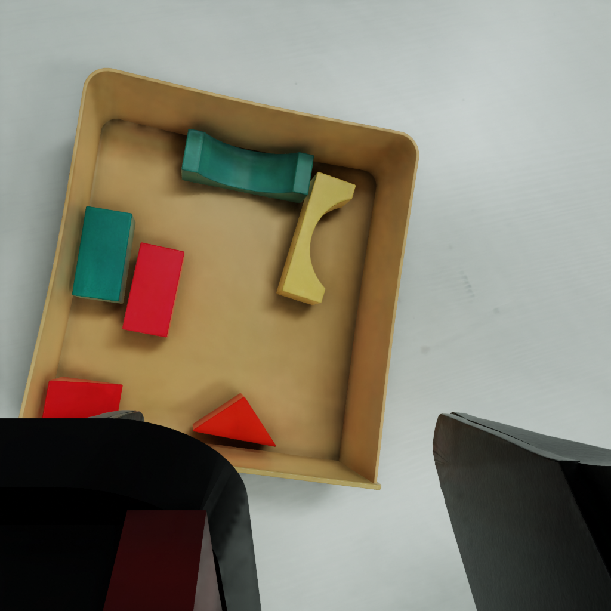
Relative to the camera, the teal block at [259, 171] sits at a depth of 0.377 meters.
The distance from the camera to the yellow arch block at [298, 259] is 0.363 meters.
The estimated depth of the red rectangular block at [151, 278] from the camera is 0.346 meters.
